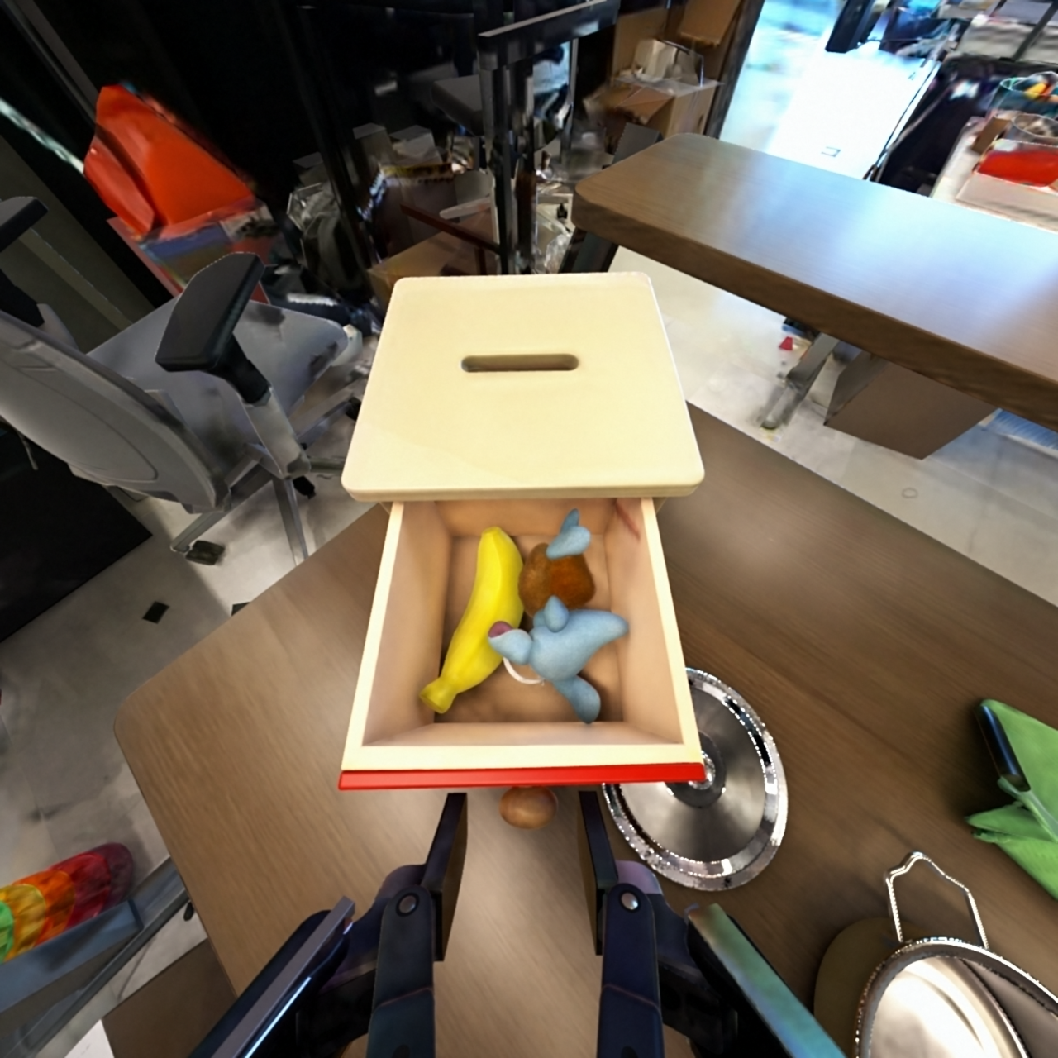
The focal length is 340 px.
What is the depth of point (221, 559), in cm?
97.9
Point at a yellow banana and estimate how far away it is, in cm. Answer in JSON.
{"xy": [463, 653], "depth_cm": 16.8}
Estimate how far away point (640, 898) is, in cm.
8.9
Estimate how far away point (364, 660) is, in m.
0.12
